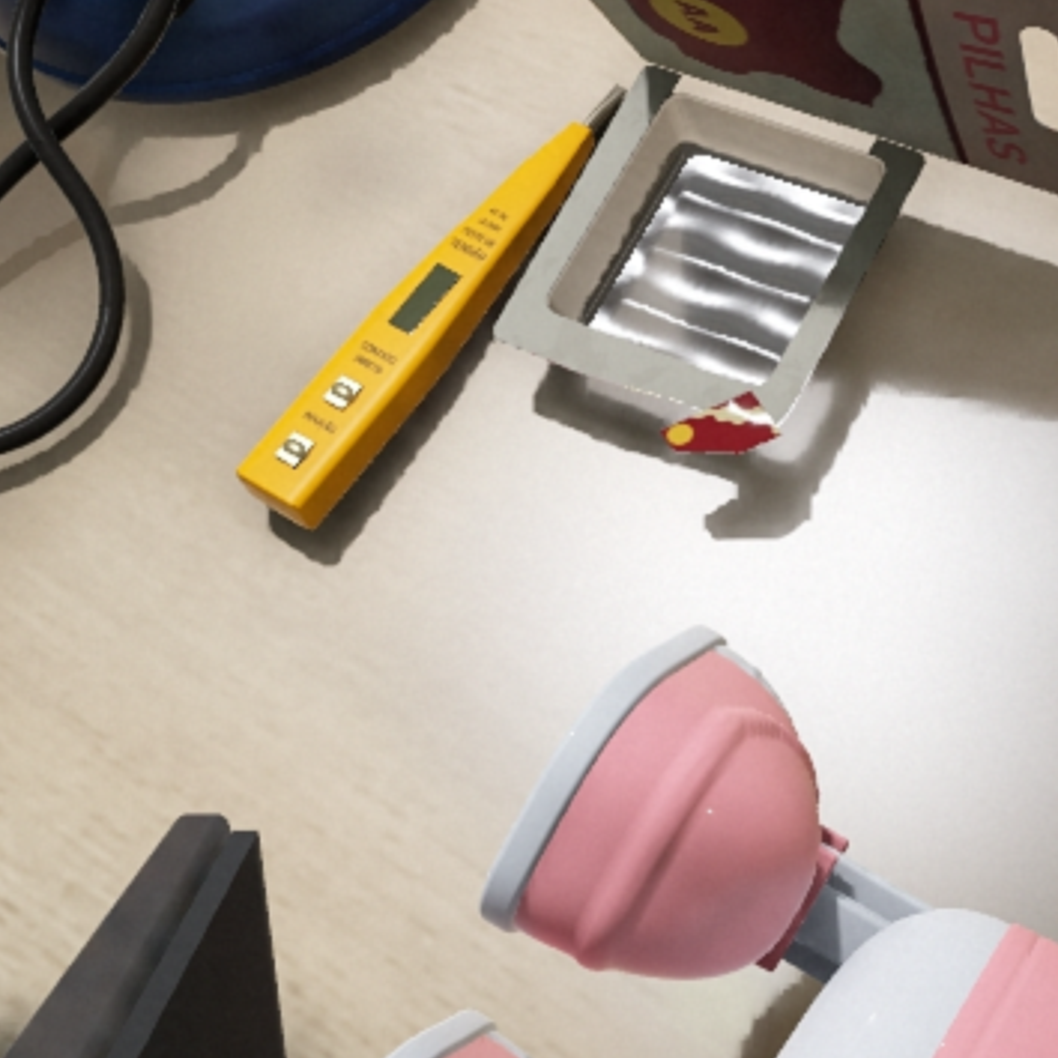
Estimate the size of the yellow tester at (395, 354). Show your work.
Actual span ≈ 12.1 cm
Edge pixels: (269, 507), (619, 86)
Apparent span = √((619 - 269)² + (507 - 86)²) = 547 px
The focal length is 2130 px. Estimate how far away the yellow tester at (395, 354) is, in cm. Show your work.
Distance = focal length · actual span / apparent span = 2130 · 12.1 / 547 = 47.1 cm
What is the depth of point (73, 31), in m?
0.470
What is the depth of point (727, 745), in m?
0.279
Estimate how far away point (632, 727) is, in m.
0.273
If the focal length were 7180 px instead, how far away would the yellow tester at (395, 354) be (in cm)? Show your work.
Distance = focal length · actual span / apparent span = 7180 · 12.1 / 547 = 158.8 cm
